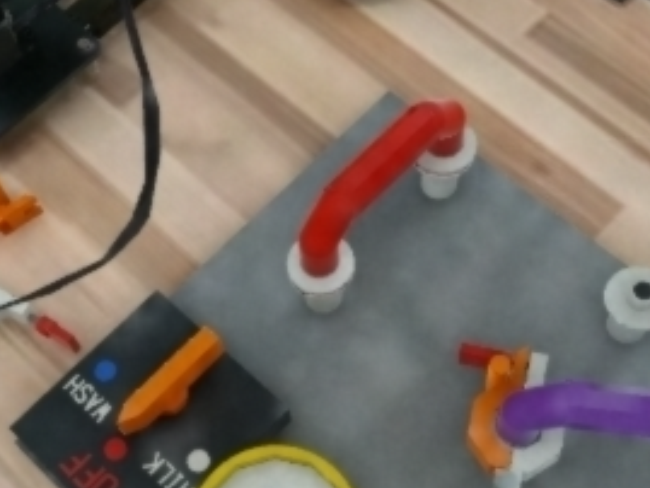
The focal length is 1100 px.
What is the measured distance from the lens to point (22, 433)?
2.107ft

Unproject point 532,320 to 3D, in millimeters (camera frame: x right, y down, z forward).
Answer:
(128, 48, 685)

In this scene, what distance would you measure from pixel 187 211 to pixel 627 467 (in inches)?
12.89

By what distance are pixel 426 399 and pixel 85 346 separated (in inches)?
8.78

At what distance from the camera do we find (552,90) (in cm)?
77.8

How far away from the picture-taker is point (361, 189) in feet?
2.013

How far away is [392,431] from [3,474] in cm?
24.4

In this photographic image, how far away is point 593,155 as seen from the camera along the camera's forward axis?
752 mm

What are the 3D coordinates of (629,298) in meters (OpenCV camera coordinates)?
(0.173, 0.032, 0.637)

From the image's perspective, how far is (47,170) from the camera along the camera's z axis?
76.9 centimetres

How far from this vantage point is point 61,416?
64.6 cm

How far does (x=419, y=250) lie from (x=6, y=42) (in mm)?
310

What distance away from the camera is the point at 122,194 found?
2.483 ft

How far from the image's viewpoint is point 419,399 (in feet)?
2.179
